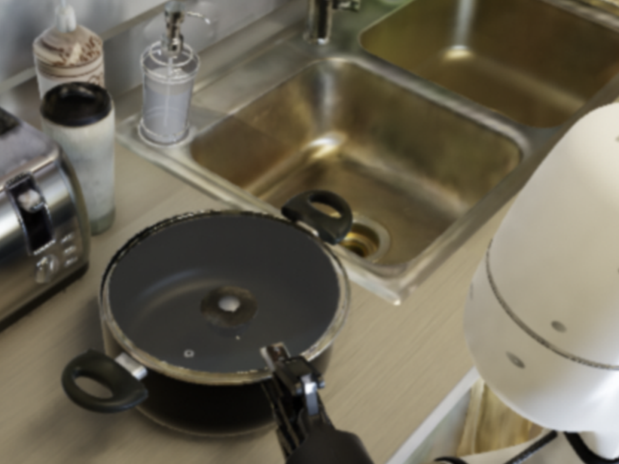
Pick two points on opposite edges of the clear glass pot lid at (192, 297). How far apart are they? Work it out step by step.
True span ≈ 25.0 cm
Opposite edges: (102, 297), (351, 297)
Span in the image = 351 - 102 = 249 px
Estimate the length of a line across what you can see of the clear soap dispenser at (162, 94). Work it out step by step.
True span ≈ 6.3 cm
Opposite edges: (143, 94), (191, 95)
Span in the image = √((191 - 143)² + (95 - 94)²) = 48 px
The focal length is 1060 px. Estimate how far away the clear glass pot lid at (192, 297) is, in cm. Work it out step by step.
Depth = focal length × true span / span in the image = 1060 × 25.0 / 249 = 106.4 cm
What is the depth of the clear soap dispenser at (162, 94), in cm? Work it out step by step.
Depth = focal length × true span / span in the image = 1060 × 6.3 / 48 = 139.1 cm
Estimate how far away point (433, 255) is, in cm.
130.4
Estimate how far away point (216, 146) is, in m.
1.507
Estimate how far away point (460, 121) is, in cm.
156.0
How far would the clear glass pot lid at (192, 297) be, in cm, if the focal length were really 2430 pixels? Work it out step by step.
Depth = focal length × true span / span in the image = 2430 × 25.0 / 249 = 244.0 cm
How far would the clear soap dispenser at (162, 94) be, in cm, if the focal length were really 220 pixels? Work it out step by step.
Depth = focal length × true span / span in the image = 220 × 6.3 / 48 = 28.9 cm
